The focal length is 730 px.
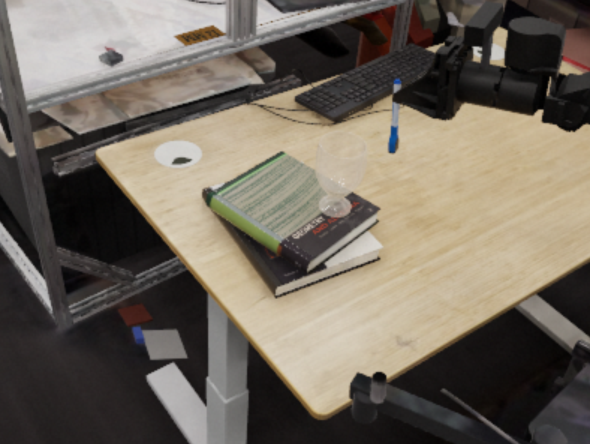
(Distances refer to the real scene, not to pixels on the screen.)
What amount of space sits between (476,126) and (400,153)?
0.227 m

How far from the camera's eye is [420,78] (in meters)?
1.015

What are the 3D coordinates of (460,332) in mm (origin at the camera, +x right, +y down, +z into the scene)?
(268, 178, 1168)

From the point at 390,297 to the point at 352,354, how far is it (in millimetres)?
144

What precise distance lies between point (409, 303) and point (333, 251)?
0.156 metres

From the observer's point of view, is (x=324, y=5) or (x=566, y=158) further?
(x=324, y=5)

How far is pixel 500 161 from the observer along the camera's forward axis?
60.96 inches

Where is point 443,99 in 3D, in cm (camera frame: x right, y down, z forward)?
(20.6, -16.8, 100.3)

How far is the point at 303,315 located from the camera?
117.2 cm

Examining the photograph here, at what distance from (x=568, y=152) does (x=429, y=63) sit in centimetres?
41.7

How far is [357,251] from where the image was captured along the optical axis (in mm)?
1252

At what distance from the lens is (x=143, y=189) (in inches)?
54.65

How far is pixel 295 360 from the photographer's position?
110.2 cm

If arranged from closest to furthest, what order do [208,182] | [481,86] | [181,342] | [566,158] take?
[481,86] → [208,182] → [566,158] → [181,342]

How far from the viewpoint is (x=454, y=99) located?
0.986 m

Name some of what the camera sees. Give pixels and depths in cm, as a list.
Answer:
- clear glass (346, 152): 125.2 cm
- black keyboard (330, 102): 163.6 cm

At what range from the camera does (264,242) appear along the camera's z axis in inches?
48.50
